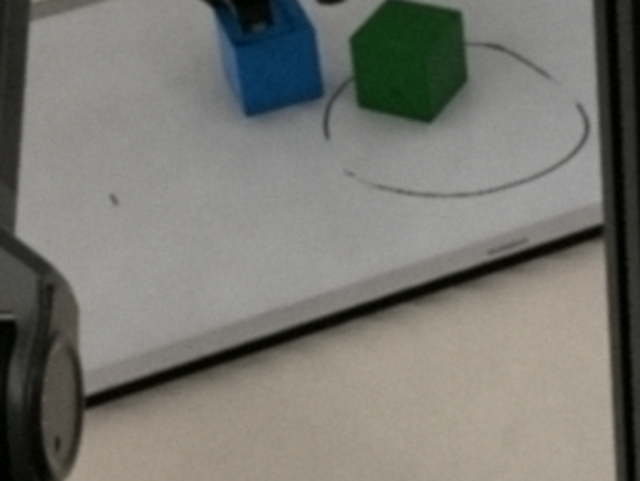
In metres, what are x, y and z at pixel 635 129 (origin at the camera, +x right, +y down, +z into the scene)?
(0.104, -0.037, 0.709)

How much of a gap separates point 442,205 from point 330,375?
0.130 meters

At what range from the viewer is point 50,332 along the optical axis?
28.86 inches

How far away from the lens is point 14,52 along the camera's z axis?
0.781 meters

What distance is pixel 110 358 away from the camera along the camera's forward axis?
107.8 cm

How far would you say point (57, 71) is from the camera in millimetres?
1295

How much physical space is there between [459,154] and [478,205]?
0.049m

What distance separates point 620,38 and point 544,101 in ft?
1.692

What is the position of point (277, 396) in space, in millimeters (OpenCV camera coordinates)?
(-21, 76, 1062)

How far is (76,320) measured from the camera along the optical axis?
2.507ft

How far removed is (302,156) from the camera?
1.197m

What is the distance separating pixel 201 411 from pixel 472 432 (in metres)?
0.135

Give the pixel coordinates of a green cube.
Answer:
[387,53]

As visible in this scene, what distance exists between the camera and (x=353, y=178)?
1174mm

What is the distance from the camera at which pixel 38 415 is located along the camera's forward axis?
0.719 m
